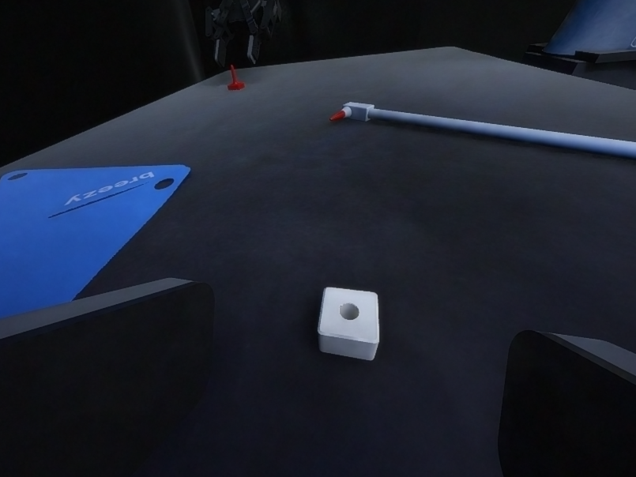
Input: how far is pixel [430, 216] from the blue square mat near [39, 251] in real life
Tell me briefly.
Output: roughly 203 mm
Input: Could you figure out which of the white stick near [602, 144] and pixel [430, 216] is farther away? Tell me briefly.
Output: The white stick near [602, 144], by depth.
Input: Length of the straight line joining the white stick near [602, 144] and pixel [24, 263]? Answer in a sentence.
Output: That's roughly 323 mm.
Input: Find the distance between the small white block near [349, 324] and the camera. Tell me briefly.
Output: 69 mm.
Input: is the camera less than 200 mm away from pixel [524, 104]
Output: No.
